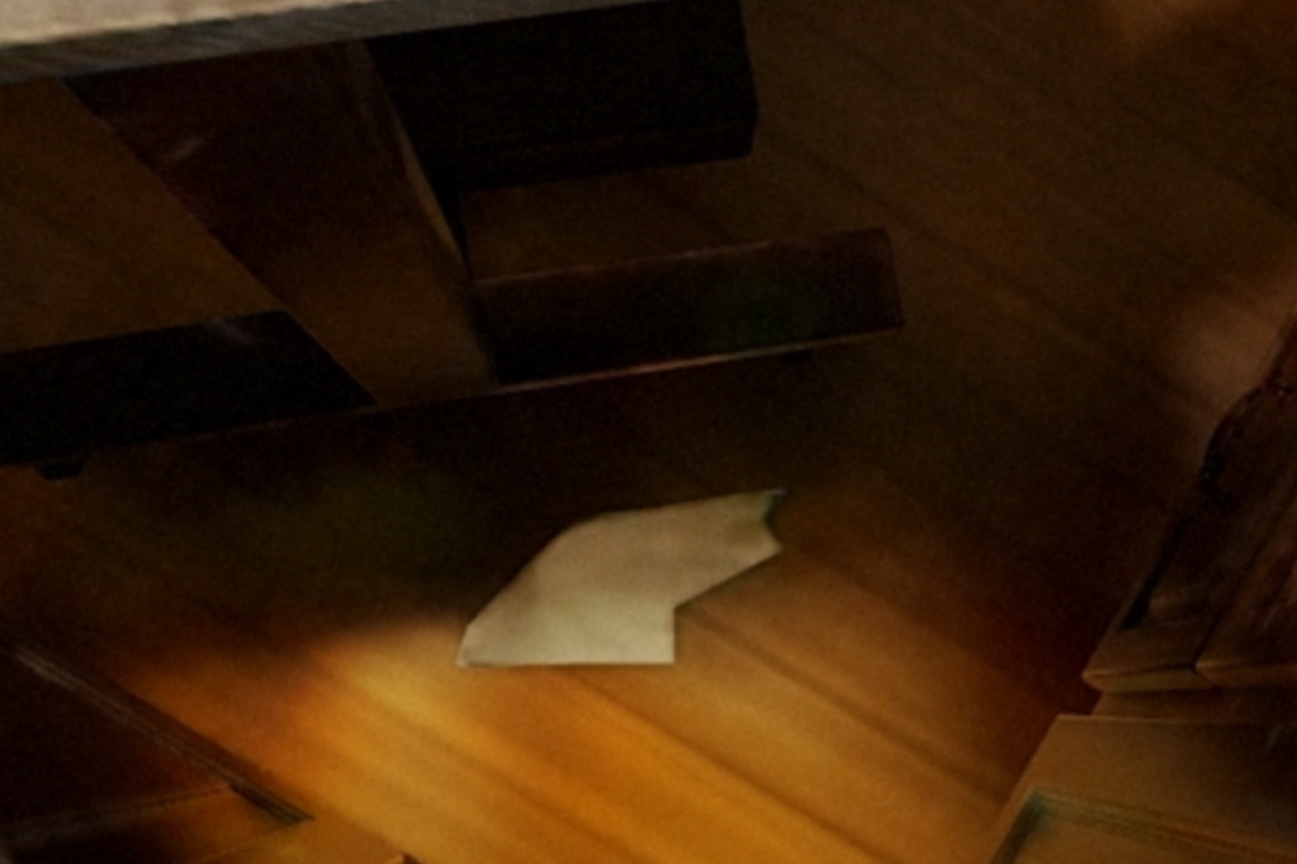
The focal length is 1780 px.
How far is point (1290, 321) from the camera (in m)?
1.206
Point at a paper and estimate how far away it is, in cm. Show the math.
Location: (606, 606)
Edges: (616, 512), (636, 661)
Size in the image = √((636 - 616)² + (661 - 512)²) = 150 px
Physical size ≈ 10.7 cm
Distance = focal length × physical size / size in the image = 1780 × 10.7 / 150 = 127.0 cm
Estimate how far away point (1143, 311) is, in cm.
133.8
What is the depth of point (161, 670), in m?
1.219
